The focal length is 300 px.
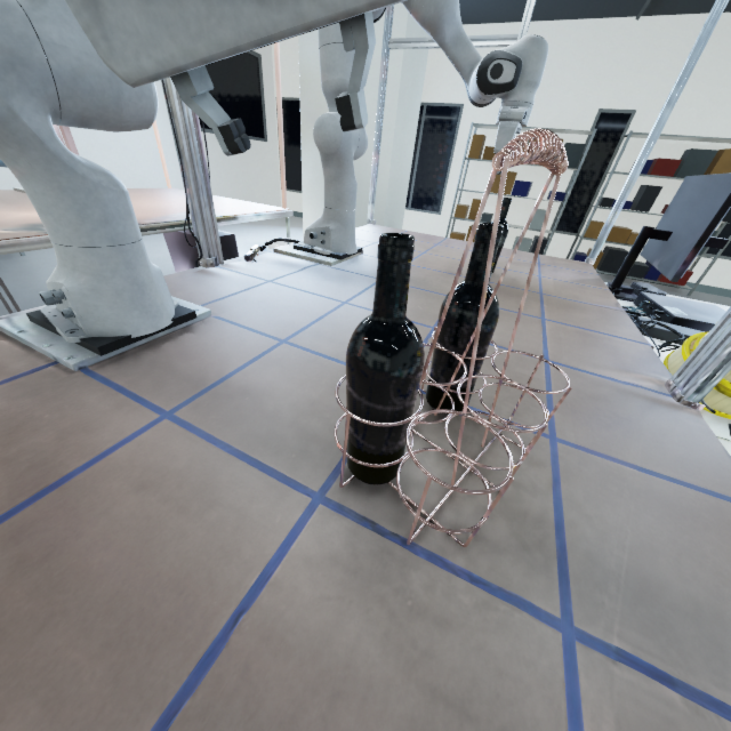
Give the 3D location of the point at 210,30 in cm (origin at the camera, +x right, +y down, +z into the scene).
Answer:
(-8.4, -18.2, 16.1)

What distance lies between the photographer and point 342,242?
103.9cm

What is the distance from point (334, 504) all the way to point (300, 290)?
621 mm

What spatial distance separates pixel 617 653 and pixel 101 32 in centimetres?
54.8

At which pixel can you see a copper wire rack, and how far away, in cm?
(560,163), 22.5 cm

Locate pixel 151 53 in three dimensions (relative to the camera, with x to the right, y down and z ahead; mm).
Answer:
(-125, -183, 174)

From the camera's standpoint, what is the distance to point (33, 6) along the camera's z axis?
0.32 meters

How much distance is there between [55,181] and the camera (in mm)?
371

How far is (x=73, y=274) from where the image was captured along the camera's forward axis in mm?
435

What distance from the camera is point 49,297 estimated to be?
47.0 centimetres

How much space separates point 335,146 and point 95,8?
2.632ft

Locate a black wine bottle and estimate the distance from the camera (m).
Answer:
(377,364), 0.242 m

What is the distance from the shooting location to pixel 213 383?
45.5 cm

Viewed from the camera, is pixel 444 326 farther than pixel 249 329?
No

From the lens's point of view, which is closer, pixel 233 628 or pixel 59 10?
pixel 233 628

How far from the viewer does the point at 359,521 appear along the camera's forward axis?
0.30 m

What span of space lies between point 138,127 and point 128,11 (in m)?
0.37

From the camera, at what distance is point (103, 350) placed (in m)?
0.46

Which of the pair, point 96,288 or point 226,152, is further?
point 96,288
